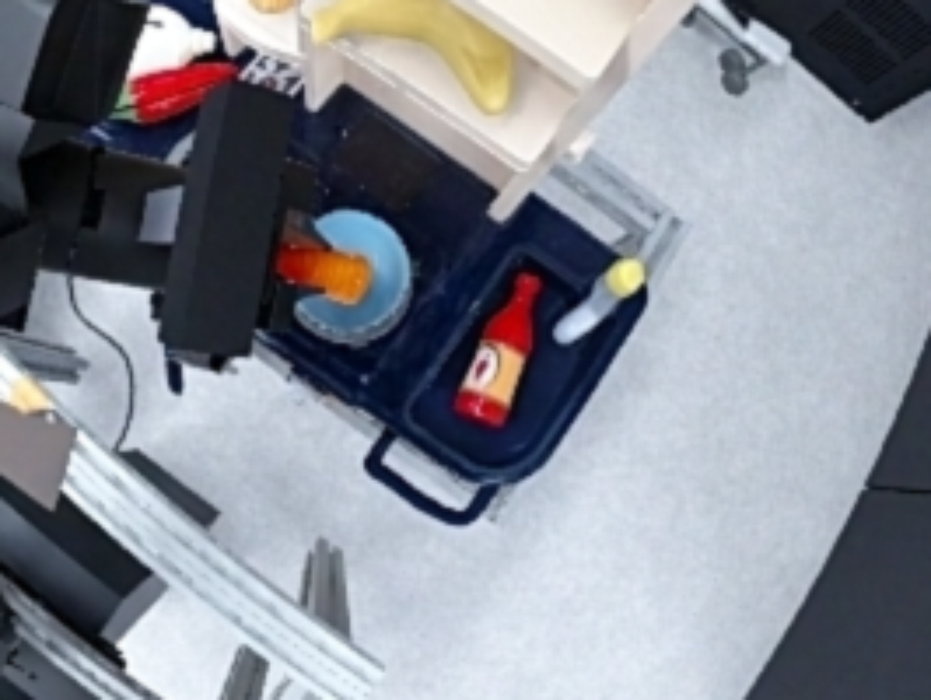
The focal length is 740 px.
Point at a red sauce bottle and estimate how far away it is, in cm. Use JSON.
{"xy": [512, 341], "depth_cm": 46.0}
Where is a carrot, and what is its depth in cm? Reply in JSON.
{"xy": [327, 274], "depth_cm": 40.7}
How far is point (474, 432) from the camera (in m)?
0.479
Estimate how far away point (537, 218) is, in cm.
48.4
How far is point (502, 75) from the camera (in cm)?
30.2
